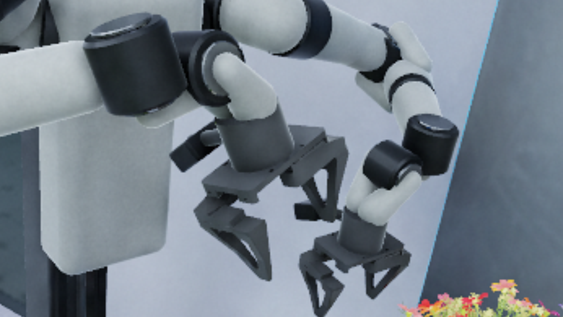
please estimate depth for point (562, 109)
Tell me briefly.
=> Measured from the camera, point (562, 109) is 42.3 in away.
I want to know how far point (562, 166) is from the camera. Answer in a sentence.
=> Seen from the camera, point (562, 166) lies at a depth of 43.2 in.
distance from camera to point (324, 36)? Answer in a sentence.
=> As far as I can tell, point (324, 36) is 43.3 in from the camera.
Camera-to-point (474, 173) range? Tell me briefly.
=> The depth of point (474, 173) is 45.9 in.
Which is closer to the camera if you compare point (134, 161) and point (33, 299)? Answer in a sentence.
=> When point (134, 161) and point (33, 299) are compared by distance to the camera, the closer is point (134, 161).
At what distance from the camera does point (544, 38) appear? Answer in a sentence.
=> From where the picture was taken, point (544, 38) is about 41.7 in away.
